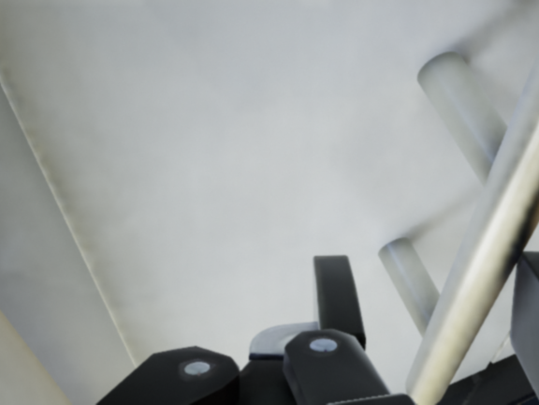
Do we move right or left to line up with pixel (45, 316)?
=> left
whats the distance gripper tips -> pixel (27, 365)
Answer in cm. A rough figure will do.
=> 11 cm
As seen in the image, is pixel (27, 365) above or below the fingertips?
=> below
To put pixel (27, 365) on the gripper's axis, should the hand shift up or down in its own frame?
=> down
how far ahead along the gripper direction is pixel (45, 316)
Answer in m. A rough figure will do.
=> 0.04 m
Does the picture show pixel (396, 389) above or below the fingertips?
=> below
